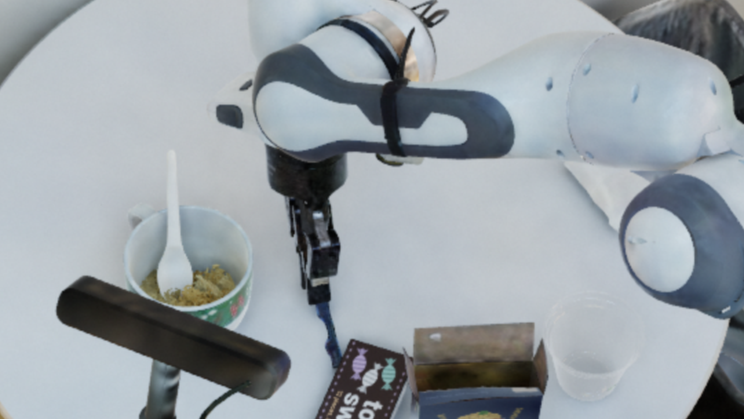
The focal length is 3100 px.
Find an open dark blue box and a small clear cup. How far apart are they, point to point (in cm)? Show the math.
Open dark blue box: pixel (502, 392), depth ≈ 272.5 cm
Small clear cup: pixel (586, 356), depth ≈ 291.6 cm
Gap in the image plane ≈ 9.1 cm
Depth gap = 291.6 - 272.5 = 19.1 cm
Distance = √(gap in the image plane² + depth gap²) = √(9.1² + 19.1²) = 21.2 cm
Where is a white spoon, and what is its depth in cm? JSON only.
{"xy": [174, 259], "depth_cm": 291.5}
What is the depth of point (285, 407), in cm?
287.4
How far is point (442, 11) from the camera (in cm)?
276.0
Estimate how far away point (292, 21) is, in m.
2.719
